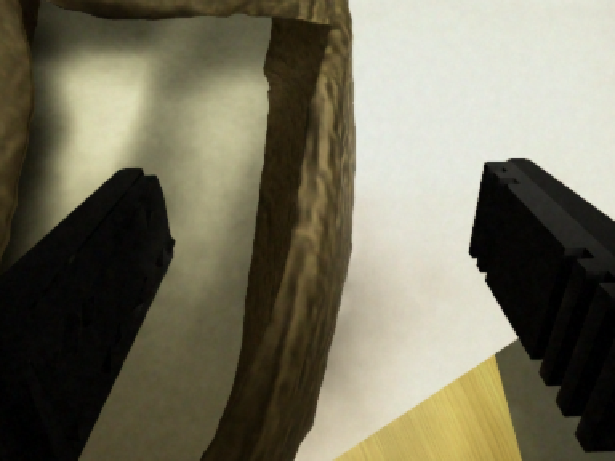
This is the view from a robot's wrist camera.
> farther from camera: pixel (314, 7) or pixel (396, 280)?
Pixel (396, 280)
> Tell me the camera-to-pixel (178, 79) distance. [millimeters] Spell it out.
One hundred thirty millimetres
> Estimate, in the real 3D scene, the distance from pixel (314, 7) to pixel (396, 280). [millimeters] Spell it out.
Ninety-three millimetres
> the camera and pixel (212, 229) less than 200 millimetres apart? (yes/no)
Yes
